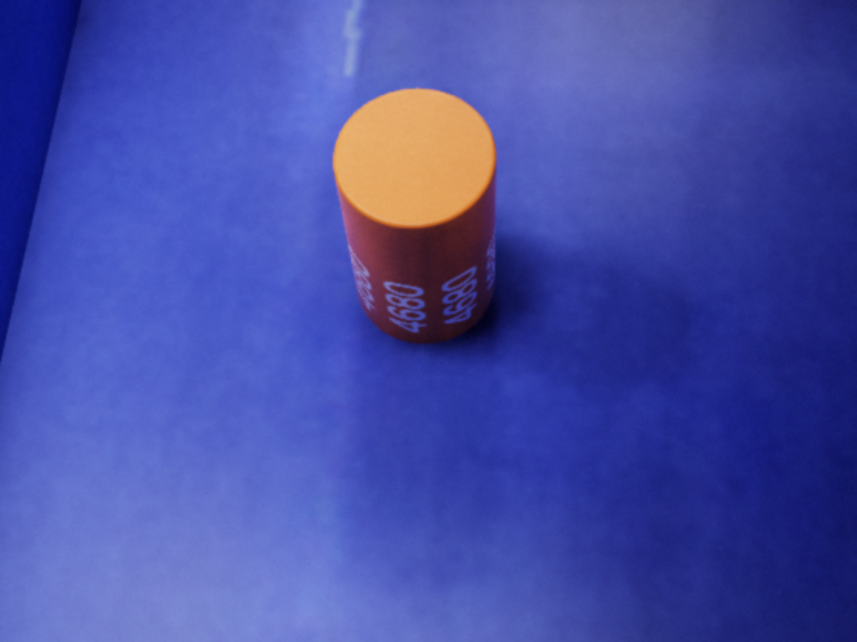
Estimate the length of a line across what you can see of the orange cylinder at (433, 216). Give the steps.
Physical size: about 4.2 cm
Edges: (343, 216), (494, 216)
Size in the image = 494 - 343 = 151 px
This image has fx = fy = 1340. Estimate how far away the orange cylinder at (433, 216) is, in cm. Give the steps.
Depth = focal length * physical size / size in the image = 1340 * 4.2 / 151 = 37.3 cm
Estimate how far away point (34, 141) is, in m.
0.450
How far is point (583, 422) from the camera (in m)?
0.405
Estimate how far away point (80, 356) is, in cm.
42.8
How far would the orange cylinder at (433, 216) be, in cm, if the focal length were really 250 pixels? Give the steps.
Depth = focal length * physical size / size in the image = 250 * 4.2 / 151 = 7.0 cm
